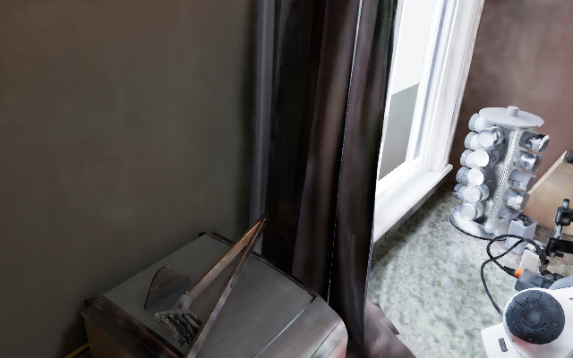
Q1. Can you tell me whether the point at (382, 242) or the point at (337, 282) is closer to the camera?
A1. It's the point at (337, 282).

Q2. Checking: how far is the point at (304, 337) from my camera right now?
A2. It's about 44.9 centimeters away.

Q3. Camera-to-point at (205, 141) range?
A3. That's 55.3 centimeters.

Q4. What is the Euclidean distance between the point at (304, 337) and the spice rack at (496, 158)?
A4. I'd say 95.0 centimeters.

